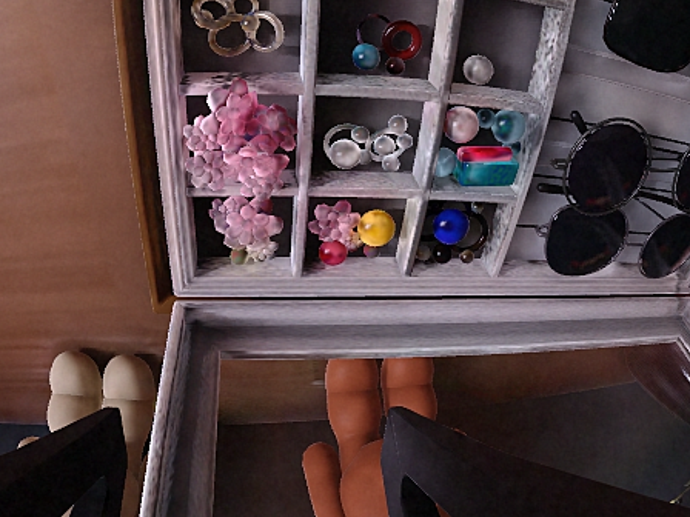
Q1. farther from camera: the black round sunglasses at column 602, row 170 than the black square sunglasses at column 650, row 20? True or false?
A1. True.

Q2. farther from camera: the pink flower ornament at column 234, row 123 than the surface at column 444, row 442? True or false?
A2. True.

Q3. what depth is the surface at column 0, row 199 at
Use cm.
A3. 25.1 centimetres.

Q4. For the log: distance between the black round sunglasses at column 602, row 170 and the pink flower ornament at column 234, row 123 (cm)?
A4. 16.6 centimetres.

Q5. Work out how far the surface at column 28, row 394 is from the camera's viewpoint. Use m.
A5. 0.361 metres.

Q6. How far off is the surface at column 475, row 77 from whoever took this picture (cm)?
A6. 19.5 centimetres.

